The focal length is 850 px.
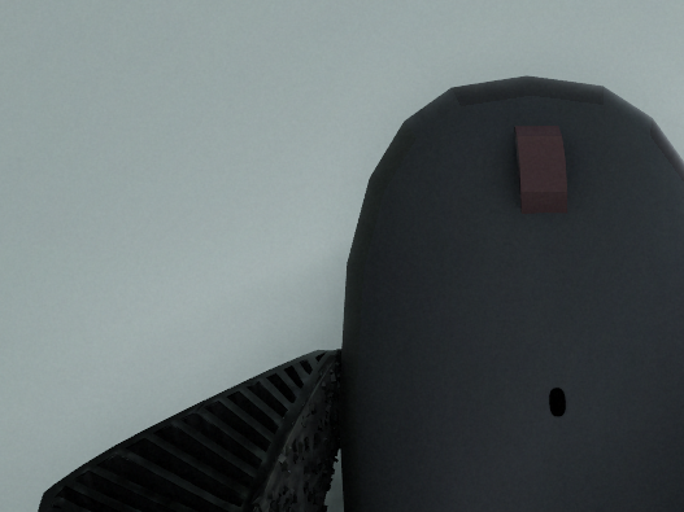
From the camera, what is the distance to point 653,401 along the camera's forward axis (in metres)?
0.102

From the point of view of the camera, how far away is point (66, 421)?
0.178 meters

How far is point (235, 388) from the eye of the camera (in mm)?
114

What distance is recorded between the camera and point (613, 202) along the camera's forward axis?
0.113 metres

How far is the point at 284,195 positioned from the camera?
182mm

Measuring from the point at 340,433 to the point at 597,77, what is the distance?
10.4cm

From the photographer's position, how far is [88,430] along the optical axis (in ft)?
0.579

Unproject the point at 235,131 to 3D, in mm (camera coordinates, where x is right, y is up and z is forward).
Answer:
(-24, 27, 187)

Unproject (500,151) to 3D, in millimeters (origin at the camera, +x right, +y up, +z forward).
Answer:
(23, 15, 119)

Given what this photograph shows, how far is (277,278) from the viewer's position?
0.584ft

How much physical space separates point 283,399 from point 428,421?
19mm

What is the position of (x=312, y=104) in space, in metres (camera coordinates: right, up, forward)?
(-0.007, 0.033, 0.186)

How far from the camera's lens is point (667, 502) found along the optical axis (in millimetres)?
98

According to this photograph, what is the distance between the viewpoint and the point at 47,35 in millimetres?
200
